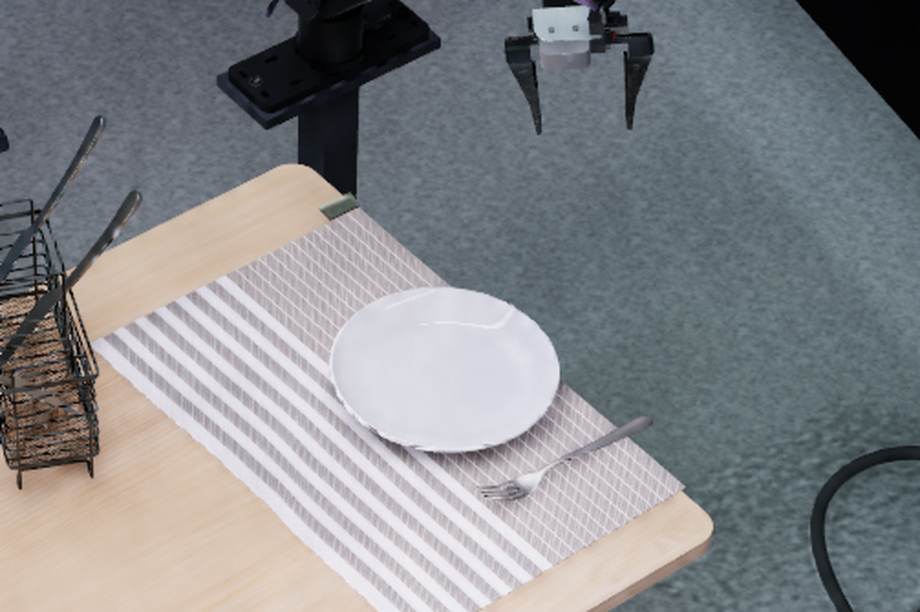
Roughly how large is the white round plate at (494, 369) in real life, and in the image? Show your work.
Actual size ~ 20.3 cm
Edges: (329, 369), (559, 369)
Apparent size = 559 - 329 = 230 px
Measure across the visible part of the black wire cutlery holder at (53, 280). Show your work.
Actual size ~ 21.8 cm
Edges: (50, 224), (50, 467)
Apparent size = 467 - 224 = 243 px
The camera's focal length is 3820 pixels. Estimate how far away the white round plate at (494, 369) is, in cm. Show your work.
Depth = focal length * actual size / apparent size = 3820 * 20.3 / 230 = 337.2 cm
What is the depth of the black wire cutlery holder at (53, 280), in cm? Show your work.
Depth = focal length * actual size / apparent size = 3820 * 21.8 / 243 = 342.7 cm
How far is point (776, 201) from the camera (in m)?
4.479
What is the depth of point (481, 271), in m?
4.368
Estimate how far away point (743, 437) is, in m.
4.210
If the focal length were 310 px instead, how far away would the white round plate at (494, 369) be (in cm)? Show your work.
Depth = focal length * actual size / apparent size = 310 * 20.3 / 230 = 27.4 cm
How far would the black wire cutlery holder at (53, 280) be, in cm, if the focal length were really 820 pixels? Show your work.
Depth = focal length * actual size / apparent size = 820 * 21.8 / 243 = 73.6 cm
